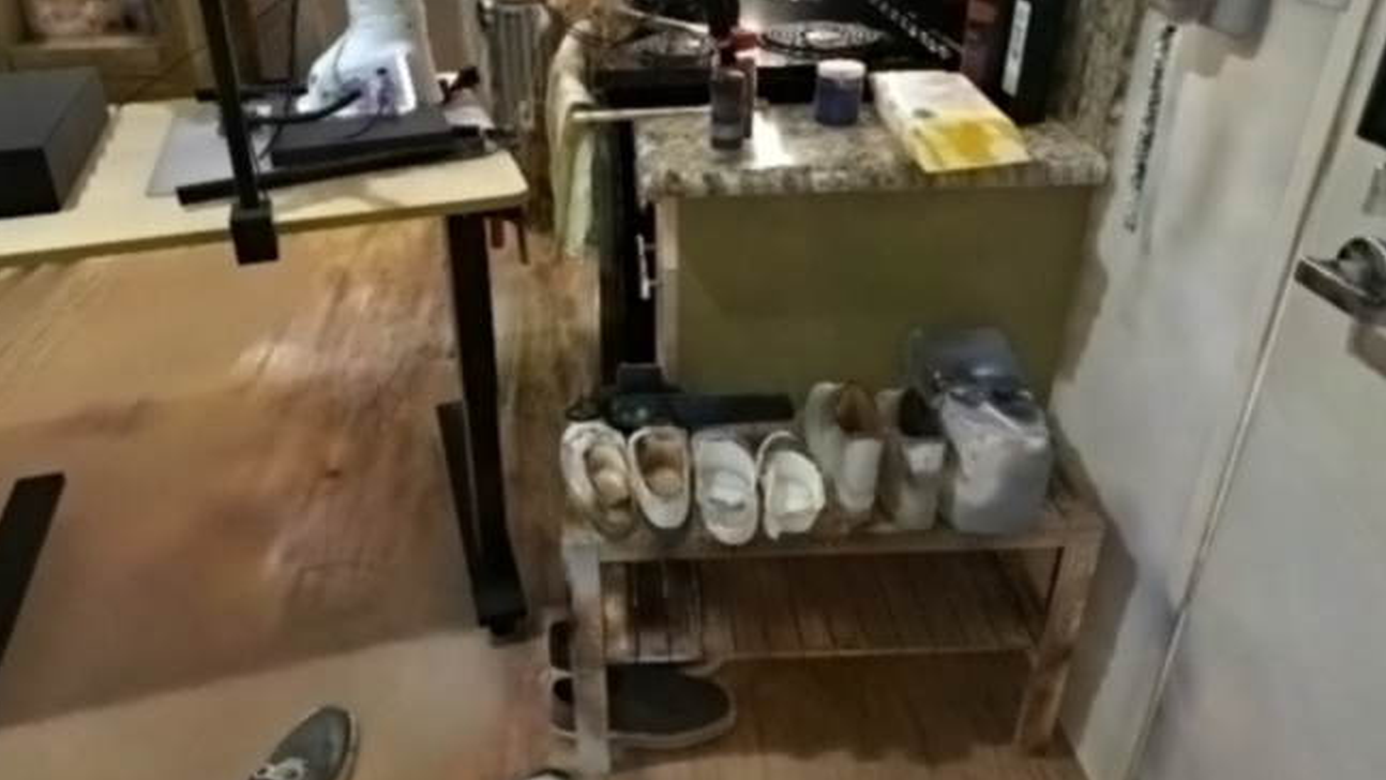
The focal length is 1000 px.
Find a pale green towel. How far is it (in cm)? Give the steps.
Pixel: (579, 189)
Edges: (571, 60), (571, 261)
Size in the image = 261 − 60 = 201 px
Real size ≈ 37.6 cm
Depth = focal length × real size / size in the image = 1000 × 37.6 / 201 = 187.1 cm
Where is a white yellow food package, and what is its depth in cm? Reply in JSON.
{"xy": [928, 108], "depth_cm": 133.2}
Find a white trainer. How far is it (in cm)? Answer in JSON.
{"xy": [710, 451], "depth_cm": 136.6}
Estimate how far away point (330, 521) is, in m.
2.023
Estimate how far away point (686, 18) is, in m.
1.886
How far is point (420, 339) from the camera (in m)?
2.673
